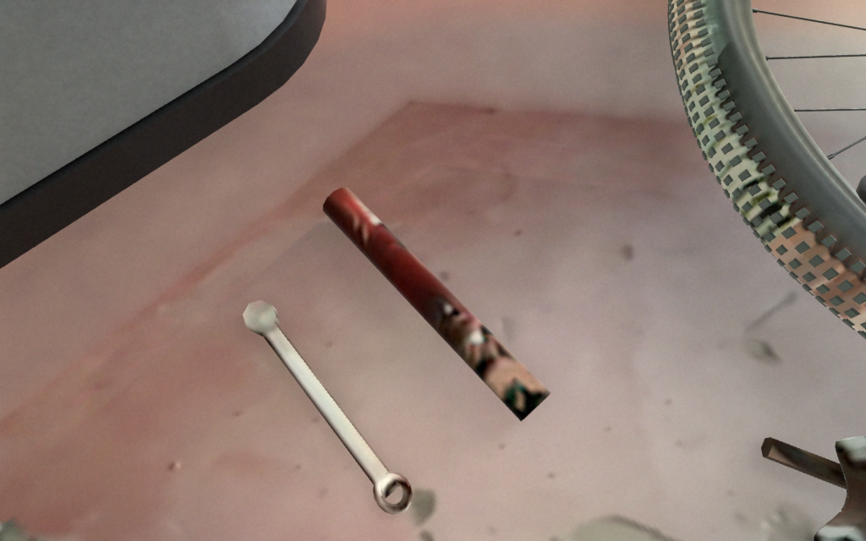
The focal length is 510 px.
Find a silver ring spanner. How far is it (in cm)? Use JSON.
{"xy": [264, 313], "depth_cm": 40.7}
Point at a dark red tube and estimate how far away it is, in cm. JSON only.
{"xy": [391, 256], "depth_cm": 39.9}
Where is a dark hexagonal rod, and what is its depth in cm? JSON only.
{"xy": [784, 454], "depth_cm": 35.1}
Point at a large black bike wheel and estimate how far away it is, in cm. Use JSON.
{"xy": [755, 127], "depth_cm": 37.5}
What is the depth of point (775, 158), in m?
0.36
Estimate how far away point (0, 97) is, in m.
0.31
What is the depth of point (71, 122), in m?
0.35
